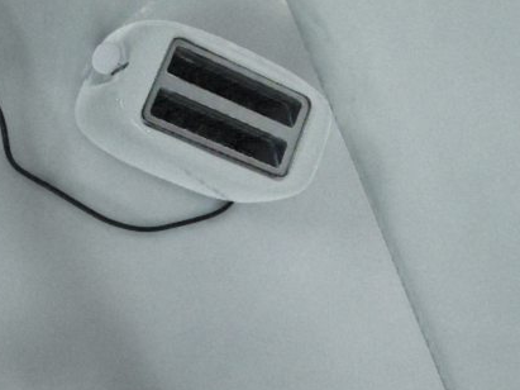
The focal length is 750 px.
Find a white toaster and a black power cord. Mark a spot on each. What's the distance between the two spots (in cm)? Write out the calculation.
White toaster: pixel (189, 103), depth ~ 71.0 cm
Black power cord: pixel (42, 182), depth ~ 76.8 cm
Difference across the image ~ 17.9 cm
Depth difference = 76.8 - 71.0 = 5.8 cm
Straight-line distance = sqrt(difference across the image**2 + depth difference**2) = sqrt(17.9**2 + 5.8**2) = 18.8 cm
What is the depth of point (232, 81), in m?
0.751
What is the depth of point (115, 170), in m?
0.815
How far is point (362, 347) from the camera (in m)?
0.917
